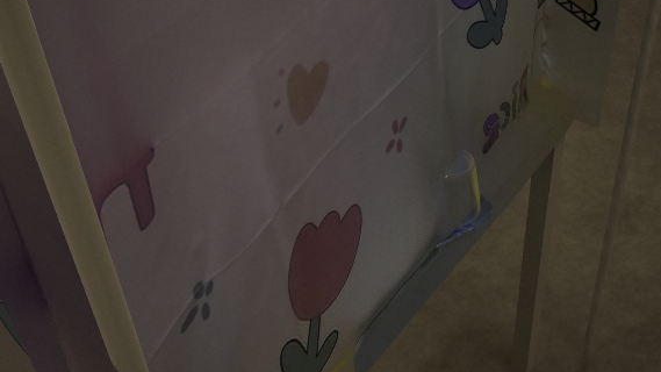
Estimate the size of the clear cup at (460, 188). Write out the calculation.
True size ≈ 9.9 cm
Opposite edges: (457, 157), (465, 224)
Size in the image = √((465 - 457)² + (224 - 157)²) = 67 px
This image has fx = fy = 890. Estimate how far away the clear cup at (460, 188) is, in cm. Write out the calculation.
Depth = focal length · true size / size in the image = 890 · 9.9 / 67 = 131.5 cm
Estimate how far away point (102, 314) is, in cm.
52.9
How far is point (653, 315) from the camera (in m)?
2.101
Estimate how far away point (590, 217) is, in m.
2.359
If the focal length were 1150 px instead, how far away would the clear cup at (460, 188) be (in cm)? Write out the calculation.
Depth = focal length · true size / size in the image = 1150 · 9.9 / 67 = 169.9 cm
